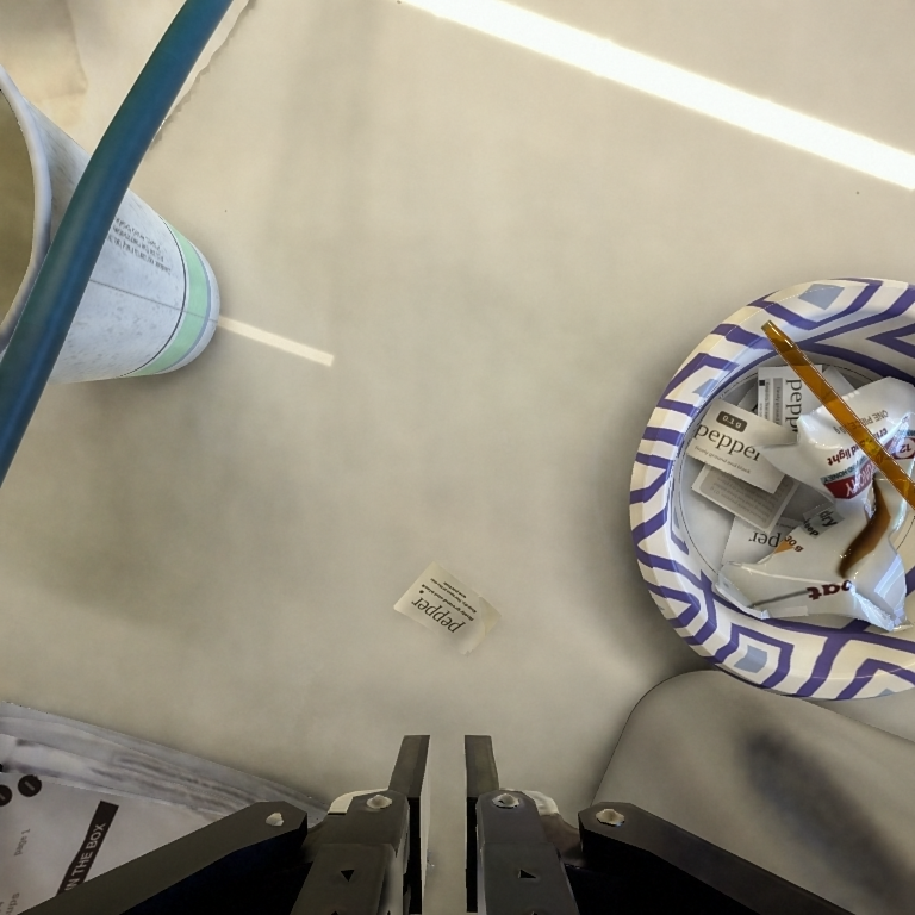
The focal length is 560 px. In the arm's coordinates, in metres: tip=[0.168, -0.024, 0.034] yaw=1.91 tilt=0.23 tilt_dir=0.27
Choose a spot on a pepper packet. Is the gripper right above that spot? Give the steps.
Pepper packet: pixel (443, 604)
Going straight down, the gripper lands at: (454, 635)
Offset right in the picture ≈ -0.005 m
Offset up in the picture ≈ 0.013 m
Picture right, in the arm's axes = (cos(yaw), sin(yaw)) = (cos(1.91), sin(1.91)) = (-0.333, 0.943)
Picture up, in the arm's axes = (-sin(yaw), cos(yaw)) = (-0.943, -0.333)
Move = offset right · picture right + offset up · picture up = -0.005 · (-0.333, 0.943) + 0.013 · (-0.943, -0.333) = (-0.011, -0.009) m
New position = tip + move = (0.168, -0.024) + (-0.011, -0.009) = (0.157, -0.033) m
Distance to move = √((-0.011)² + (-0.009)²) = 0.014 m
Lined up (within 0.02 m)? 0.014 < 0.02, so yes
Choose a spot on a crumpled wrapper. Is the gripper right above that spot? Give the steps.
Crumpled wrapper: pixel (829, 555)
Going straight down, the gripper lands at: (454, 635)
Offset right in the picture ≈ 0.142 m
Offset up in the picture ≈ 0.042 m
Picture right, in the arm's axes = (cos(yaw), sin(yaw)) = (cos(1.91), sin(1.91)) = (-0.333, 0.943)
Picture up, in the arm's axes = (-sin(yaw), cos(yaw)) = (-0.943, -0.333)
Move = offset right · picture right + offset up · picture up = 0.142 · (-0.333, 0.943) + 0.042 · (-0.943, -0.333) = (-0.087, 0.120) m
New position = tip + move = (0.168, -0.024) + (-0.087, 0.120) = (0.081, 0.096) m
Distance to move = √((-0.087)² + 0.120²) = 0.148 m
Lined up (within 0.02 m)? 0.148 ≥ 0.02, so no
